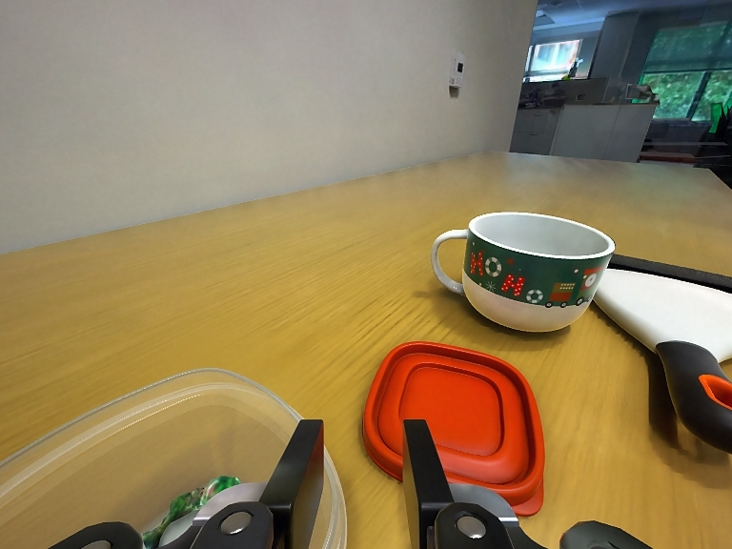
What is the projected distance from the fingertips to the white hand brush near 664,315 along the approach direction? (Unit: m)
about 0.174 m

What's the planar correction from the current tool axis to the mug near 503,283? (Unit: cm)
right 11.2 cm, up 5.0 cm

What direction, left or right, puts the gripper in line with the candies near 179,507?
left

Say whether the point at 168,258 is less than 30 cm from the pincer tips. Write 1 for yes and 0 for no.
0

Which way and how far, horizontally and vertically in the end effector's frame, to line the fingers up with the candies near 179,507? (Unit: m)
left 0.088 m, down 0.054 m

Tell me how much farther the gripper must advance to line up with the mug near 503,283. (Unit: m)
about 0.161 m

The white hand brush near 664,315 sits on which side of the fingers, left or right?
right

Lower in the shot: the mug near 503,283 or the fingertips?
the fingertips

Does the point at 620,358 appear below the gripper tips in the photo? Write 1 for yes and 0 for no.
0

